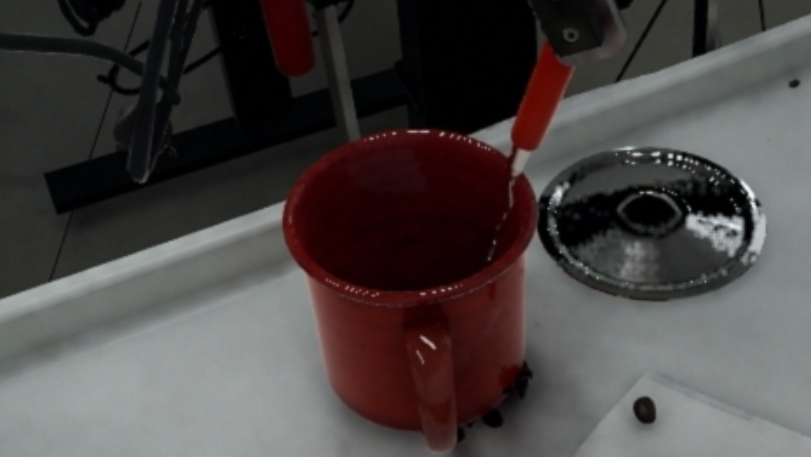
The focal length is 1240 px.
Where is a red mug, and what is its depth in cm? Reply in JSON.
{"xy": [415, 177], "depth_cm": 49.0}
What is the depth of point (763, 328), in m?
0.491
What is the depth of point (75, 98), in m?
1.945
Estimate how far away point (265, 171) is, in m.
1.757
